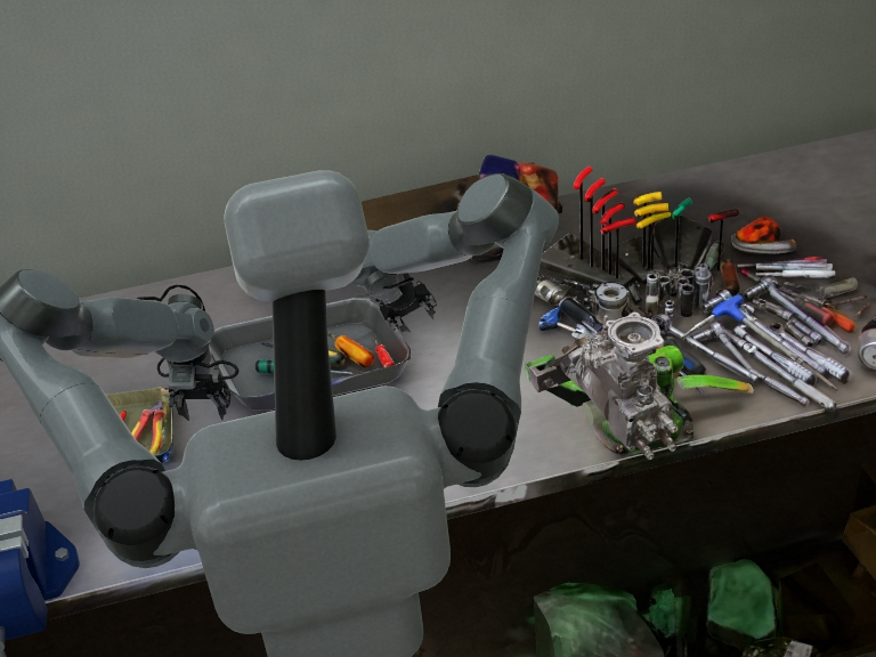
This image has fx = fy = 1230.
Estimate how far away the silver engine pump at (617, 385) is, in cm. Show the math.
Actual size ≈ 20.1 cm
Edges: (606, 315), (627, 448)
Size in pixels = sqrt((627 - 606)^2 + (448 - 315)^2) = 135 px
Depth = focal length * actual size / size in pixels = 1230 * 20.1 / 135 = 183.1 cm
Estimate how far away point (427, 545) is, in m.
1.507
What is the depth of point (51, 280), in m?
1.669
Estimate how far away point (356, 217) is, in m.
1.315
